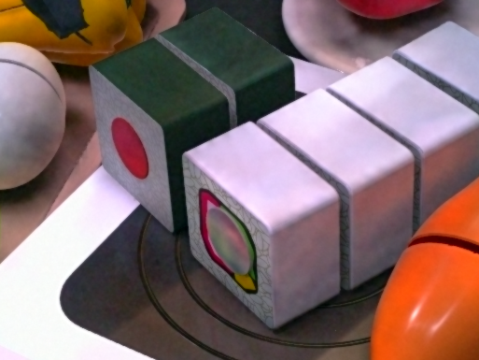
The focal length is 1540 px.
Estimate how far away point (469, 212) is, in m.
0.365
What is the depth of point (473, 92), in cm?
39.9
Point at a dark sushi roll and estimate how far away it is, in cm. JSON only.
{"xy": [155, 93], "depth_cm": 40.5}
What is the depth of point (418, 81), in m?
0.404
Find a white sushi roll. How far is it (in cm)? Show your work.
Position in the image: (256, 200)
Edges: (187, 150), (339, 293)
Size in the image = sqrt((339 - 187)**2 + (293 - 150)**2) = 209 px
Physical size ~ 5.3 cm
Distance from the camera = focal length * physical size / size in the image = 1540 * 5.3 / 209 = 39.1 cm
